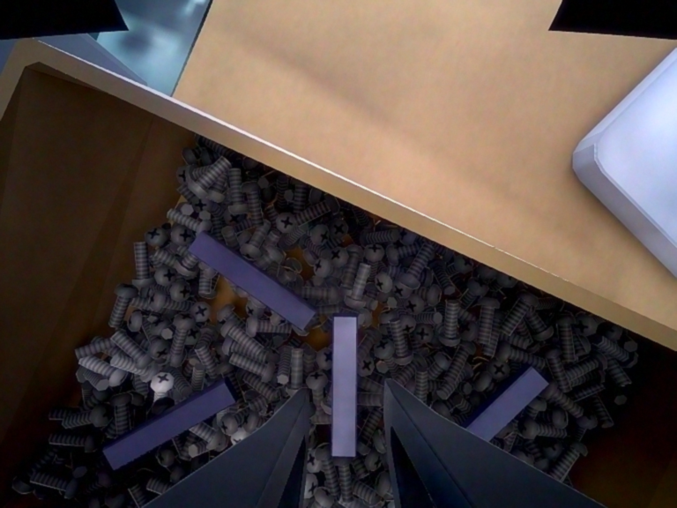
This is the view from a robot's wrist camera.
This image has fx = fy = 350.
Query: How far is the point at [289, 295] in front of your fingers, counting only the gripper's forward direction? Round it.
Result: around 2 cm
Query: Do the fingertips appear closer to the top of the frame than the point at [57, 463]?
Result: yes
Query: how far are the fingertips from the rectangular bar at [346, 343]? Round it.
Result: around 2 cm
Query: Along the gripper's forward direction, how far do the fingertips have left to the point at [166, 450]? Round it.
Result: around 1 cm
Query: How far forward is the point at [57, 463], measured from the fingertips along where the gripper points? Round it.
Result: around 1 cm
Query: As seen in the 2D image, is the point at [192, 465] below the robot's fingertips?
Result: yes
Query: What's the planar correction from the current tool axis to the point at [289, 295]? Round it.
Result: left 2 cm and up 3 cm
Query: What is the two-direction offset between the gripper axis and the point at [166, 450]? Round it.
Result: left 7 cm and down 3 cm
